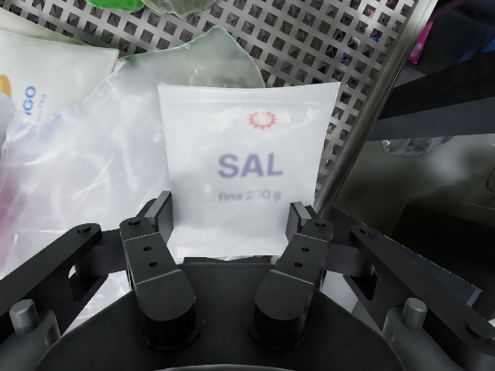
What tool-frame translation puts the tip on the white flour bag at column 52, row 70? No need to be exact.
16 cm left, 9 cm up, 10 cm forward.

